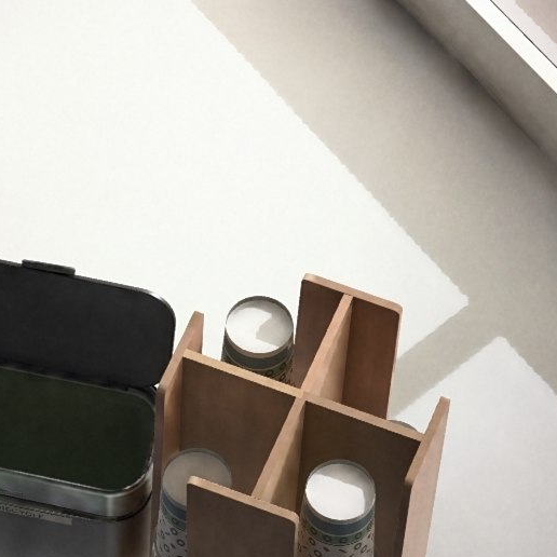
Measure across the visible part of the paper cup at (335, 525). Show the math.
True span ≈ 6.0 cm
Edges: (304, 522), (374, 530)
Apparent span = sqrt((374 - 304)^2 + (530 - 522)^2) = 70 px
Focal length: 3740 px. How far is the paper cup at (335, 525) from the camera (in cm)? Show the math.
Distance = focal length * true span / apparent span = 3740 * 6.0 / 70 = 320.6 cm
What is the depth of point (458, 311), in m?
3.653
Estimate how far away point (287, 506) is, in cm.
317.5
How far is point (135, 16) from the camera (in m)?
3.840
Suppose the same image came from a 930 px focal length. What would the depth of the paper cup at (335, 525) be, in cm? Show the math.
Distance = focal length * true span / apparent span = 930 * 6.0 / 70 = 79.7 cm
